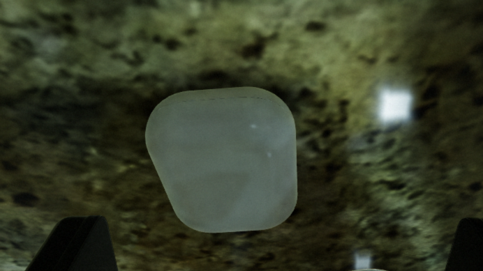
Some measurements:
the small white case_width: 4 cm
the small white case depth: 11 cm
